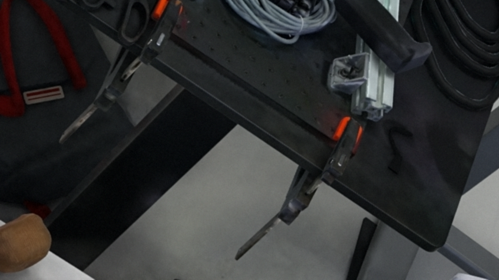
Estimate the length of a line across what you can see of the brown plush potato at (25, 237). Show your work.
Real size ~ 6.5 cm
Edge pixels: (25, 214), (25, 268)
Size in pixels = 268 - 214 = 54 px
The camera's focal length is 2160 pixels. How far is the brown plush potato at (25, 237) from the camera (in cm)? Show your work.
Depth = focal length * real size / size in pixels = 2160 * 6.5 / 54 = 260.0 cm
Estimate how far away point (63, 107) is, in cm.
323.4
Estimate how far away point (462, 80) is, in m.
2.78
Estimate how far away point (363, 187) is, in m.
2.60
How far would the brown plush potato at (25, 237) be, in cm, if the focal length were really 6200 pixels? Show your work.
Depth = focal length * real size / size in pixels = 6200 * 6.5 / 54 = 746.3 cm
